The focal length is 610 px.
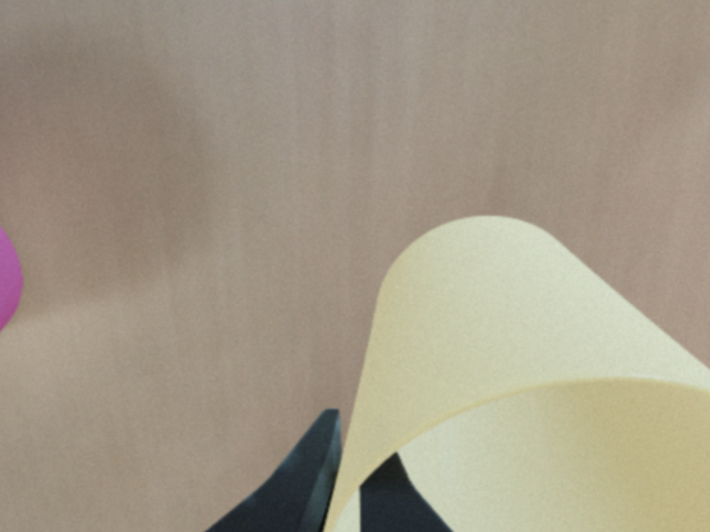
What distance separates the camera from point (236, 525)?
0.251ft

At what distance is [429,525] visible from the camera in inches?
2.96

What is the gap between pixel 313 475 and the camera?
0.090 metres

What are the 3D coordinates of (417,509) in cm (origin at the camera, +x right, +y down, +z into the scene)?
(0.8, 3.3, 7.9)

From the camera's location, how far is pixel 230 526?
0.250 ft

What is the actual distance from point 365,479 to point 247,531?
0.020 metres

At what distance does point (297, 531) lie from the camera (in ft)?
0.247

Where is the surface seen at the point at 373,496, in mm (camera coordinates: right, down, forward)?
(3, 32, 83)

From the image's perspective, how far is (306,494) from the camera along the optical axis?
0.276 feet

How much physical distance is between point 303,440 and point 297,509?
0.080ft

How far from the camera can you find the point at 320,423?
11.2cm

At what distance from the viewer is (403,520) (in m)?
0.077

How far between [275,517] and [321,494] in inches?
0.67

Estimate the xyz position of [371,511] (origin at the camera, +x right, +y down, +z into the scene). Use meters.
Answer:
(0.002, 0.033, 0.079)

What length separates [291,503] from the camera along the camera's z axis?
0.082m

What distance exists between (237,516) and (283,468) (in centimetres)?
1.5
